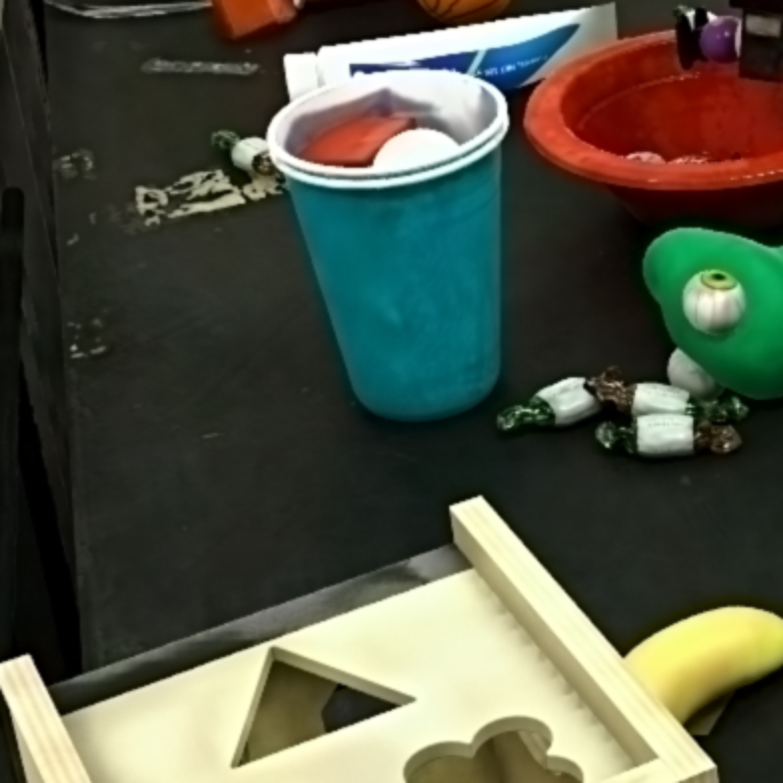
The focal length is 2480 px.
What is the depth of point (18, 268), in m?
1.283
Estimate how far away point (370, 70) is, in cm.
128.7
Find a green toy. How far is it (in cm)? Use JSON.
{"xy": [782, 348], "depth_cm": 97.1}
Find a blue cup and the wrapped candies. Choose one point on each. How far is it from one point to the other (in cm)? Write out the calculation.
Blue cup: pixel (436, 352), depth ≈ 99.0 cm
Wrapped candies: pixel (674, 438), depth ≈ 96.0 cm
Gap across the image ≈ 9.9 cm
Depth gap = 99.0 - 96.0 = 3.0 cm
Total distance = √(gap across the image² + depth gap²) = √(9.9² + 3.0²) = 10.3 cm
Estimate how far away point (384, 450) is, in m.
0.992
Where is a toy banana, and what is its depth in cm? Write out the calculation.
Position in the image: (732, 652)
Edges: (712, 611), (746, 684)
Apparent size = √((746 - 712)² + (684 - 611)²) = 81 px
Actual size ≈ 2.6 cm
Depth = focal length · actual size / apparent size = 2480 · 2.6 / 81 = 79.6 cm
